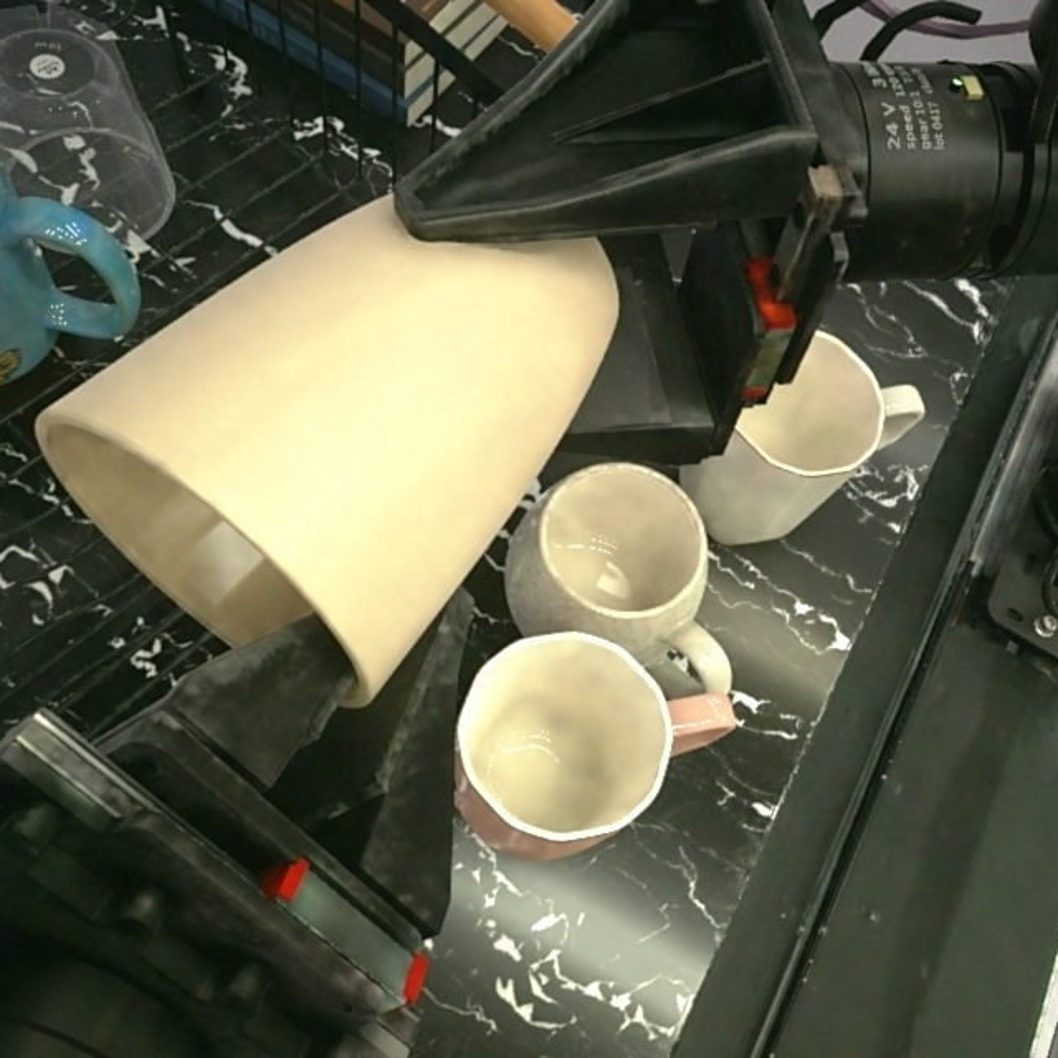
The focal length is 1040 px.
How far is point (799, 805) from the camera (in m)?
0.550
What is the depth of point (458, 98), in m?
0.674
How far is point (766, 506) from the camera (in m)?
0.518
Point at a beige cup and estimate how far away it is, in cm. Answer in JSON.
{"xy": [266, 409], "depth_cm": 17.5}
